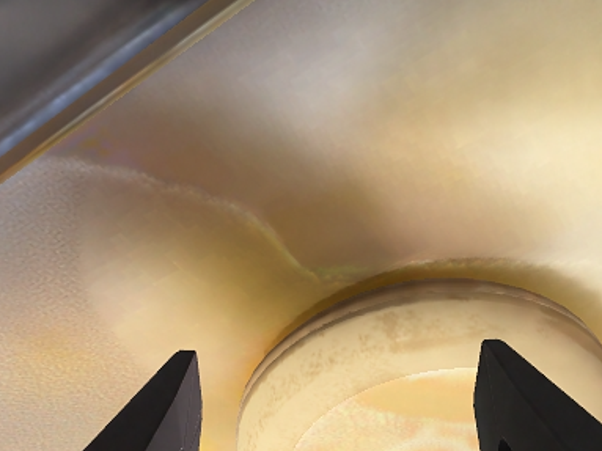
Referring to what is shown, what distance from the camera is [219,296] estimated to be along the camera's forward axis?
0.621ft

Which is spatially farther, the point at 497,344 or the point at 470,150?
the point at 470,150

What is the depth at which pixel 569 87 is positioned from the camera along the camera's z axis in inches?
6.08

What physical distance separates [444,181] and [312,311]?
0.176ft

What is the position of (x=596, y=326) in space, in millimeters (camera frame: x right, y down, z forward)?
(87, 29, 205)

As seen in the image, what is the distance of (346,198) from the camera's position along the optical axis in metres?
0.171

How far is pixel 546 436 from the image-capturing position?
81mm

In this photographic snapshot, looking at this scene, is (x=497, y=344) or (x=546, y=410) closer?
(x=546, y=410)

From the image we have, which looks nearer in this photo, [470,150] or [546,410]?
[546,410]

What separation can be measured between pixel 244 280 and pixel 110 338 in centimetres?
4.3

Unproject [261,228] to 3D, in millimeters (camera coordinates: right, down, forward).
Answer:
(-10, 1, 175)

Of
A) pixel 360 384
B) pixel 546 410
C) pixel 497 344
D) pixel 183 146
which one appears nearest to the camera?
pixel 546 410

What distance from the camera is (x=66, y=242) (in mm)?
175

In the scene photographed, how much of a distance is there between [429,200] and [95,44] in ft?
0.288

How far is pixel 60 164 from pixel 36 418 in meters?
0.095

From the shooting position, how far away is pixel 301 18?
141 millimetres

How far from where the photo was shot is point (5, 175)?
16.2 cm

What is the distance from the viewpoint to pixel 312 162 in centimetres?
16.4

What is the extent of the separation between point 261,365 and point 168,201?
5.5 cm

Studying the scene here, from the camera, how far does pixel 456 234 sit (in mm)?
180

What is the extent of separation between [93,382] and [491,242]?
121mm

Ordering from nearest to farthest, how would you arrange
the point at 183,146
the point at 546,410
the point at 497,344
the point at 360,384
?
the point at 546,410
the point at 497,344
the point at 183,146
the point at 360,384

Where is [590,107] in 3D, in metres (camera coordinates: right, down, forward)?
(0.067, -0.027, 0.158)
